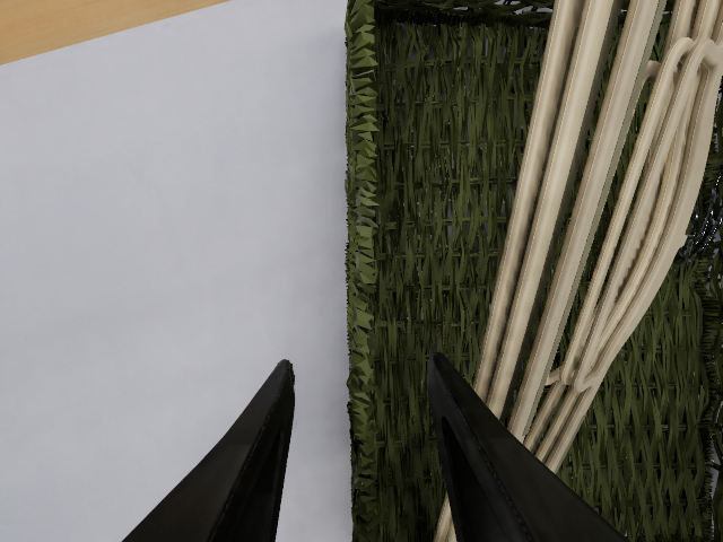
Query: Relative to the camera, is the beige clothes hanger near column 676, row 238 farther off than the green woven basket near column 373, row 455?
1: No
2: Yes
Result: 2
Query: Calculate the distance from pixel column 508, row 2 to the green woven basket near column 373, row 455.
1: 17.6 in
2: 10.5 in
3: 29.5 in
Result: 2
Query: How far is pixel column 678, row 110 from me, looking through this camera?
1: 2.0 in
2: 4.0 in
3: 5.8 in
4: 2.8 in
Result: 2
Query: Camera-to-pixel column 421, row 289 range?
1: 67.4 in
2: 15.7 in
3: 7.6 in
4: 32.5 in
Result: 3
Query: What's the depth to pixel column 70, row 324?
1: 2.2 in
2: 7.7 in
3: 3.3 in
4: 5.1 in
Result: 2
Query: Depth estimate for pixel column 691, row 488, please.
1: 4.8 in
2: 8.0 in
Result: 2
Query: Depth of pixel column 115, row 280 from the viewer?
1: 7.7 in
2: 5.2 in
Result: 1
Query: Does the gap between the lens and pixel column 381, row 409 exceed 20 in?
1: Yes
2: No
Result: 2
